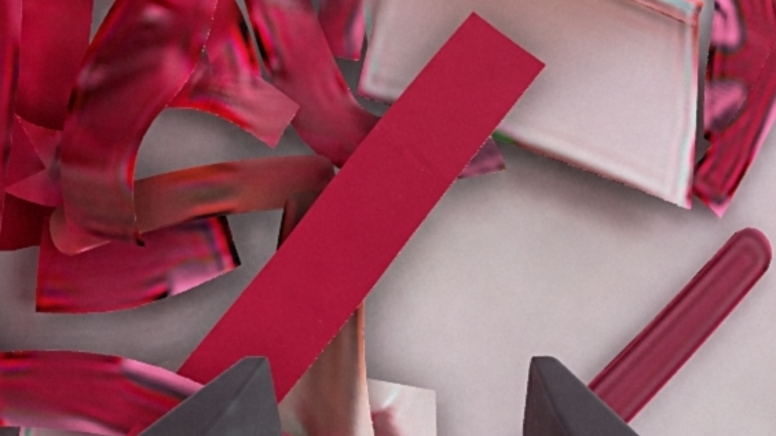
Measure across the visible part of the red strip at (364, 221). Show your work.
True size ≈ 2.0 cm
Edges: (324, 189), (400, 250)
Size in the image = √((400 - 324)² + (250 - 189)²) = 97 px
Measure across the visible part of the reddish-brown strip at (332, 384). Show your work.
True size ≈ 1.5 cm
Edges: (291, 388), (365, 382)
Size in the image = √((365 - 291)² + (388 - 382)²) = 74 px
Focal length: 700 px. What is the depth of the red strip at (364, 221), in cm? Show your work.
Depth = focal length · true size / size in the image = 700 · 2.0 / 97 = 14.4 cm
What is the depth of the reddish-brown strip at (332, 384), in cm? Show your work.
Depth = focal length · true size / size in the image = 700 · 1.5 / 74 = 14.2 cm
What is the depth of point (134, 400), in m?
0.130
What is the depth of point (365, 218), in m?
0.140
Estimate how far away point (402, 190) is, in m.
0.141
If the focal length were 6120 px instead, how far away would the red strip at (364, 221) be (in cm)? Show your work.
Depth = focal length · true size / size in the image = 6120 · 2.0 / 97 = 126.2 cm
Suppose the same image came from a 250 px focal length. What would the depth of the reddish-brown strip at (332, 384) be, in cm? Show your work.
Depth = focal length · true size / size in the image = 250 · 1.5 / 74 = 5.1 cm
